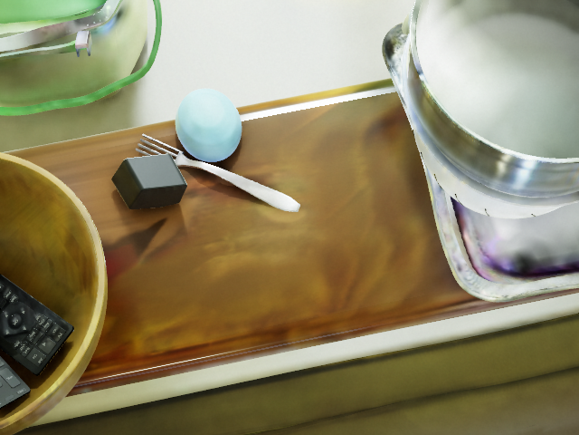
<question>So how far away from us is the black remote control at (45, 333) in this picture (feet)?</question>
<answer>3.8</answer>
<question>how far between the black remote control at (45, 333) and the fork at (265, 196)
Report lengths in feet.</question>
<answer>0.9</answer>
<question>So how far away from us is the fork at (265, 196) in this picture (feet)?</question>
<answer>4.2</answer>
<question>Tell me how far into the scene the small dark grey box at (136, 188) sits, measured from the camera. Report lengths in feet.</question>
<answer>4.0</answer>
<question>Measure the straight-line distance from the small dark grey box at (136, 188) to point (385, 55). Report lengths in feet.</question>
<answer>0.9</answer>
<question>Tell me the distance between the camera and point (287, 174). Report lengths in feet.</question>
<answer>4.2</answer>
<question>Is point (391, 137) more distant from the camera than 1.8ft?</question>
<answer>Yes.</answer>
<question>Of the two, point (54, 362) and point (165, 410), which is closest to the camera?</question>
<answer>point (54, 362)</answer>
